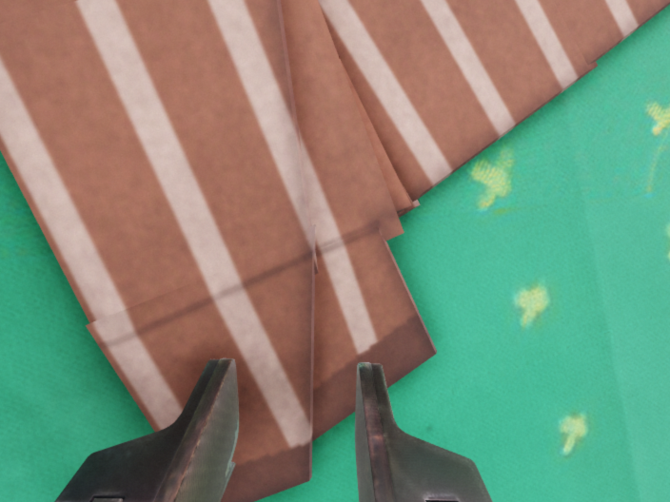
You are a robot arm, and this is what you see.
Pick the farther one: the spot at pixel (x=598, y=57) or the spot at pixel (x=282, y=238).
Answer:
The spot at pixel (x=598, y=57)
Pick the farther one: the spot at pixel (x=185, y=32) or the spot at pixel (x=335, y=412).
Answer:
The spot at pixel (x=335, y=412)
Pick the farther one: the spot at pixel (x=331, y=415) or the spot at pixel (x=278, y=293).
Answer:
The spot at pixel (x=331, y=415)
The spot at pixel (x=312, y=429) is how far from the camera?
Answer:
11.3 cm
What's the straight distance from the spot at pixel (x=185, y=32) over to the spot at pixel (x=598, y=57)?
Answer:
12.4 cm
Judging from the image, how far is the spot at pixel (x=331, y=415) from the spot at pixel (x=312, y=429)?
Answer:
0.7 cm
